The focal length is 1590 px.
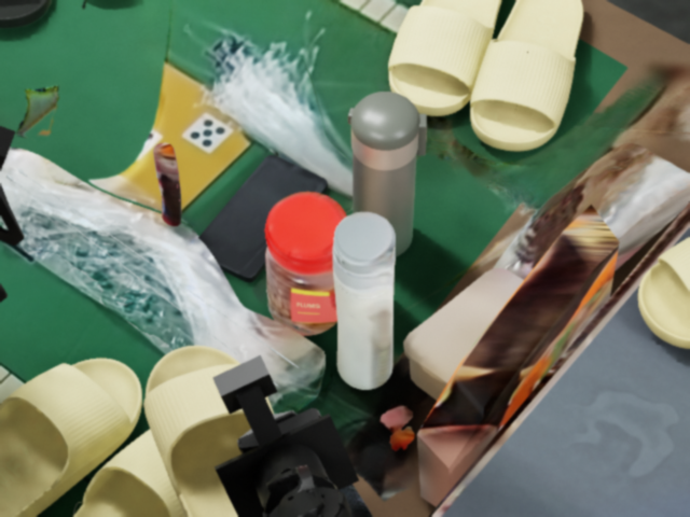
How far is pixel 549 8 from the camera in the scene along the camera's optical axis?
1899 mm

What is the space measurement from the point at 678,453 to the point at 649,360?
10.2 cm

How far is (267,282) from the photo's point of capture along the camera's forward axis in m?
1.642

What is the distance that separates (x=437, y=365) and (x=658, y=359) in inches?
8.43

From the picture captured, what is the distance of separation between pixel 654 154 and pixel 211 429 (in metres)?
0.635

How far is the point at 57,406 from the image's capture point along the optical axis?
152.8 centimetres

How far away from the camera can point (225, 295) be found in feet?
5.465

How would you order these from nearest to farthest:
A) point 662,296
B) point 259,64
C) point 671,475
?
1. point 671,475
2. point 662,296
3. point 259,64

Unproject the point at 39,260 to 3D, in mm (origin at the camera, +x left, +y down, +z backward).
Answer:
(329, 2, -1717)

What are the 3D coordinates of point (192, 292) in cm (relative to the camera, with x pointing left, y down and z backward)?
(15.9, 3.6, -166.6)

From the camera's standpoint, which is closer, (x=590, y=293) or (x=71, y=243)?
(x=590, y=293)

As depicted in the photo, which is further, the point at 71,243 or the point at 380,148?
the point at 71,243

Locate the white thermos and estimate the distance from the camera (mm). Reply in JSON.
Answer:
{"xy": [357, 369], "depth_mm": 1593}

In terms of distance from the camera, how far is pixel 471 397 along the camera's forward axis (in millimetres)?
1473

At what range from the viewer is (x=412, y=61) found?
71.39 inches

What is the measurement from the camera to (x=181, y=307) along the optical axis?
5.450 ft

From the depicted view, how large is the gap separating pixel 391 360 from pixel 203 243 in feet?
0.838

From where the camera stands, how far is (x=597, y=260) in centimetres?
155.0
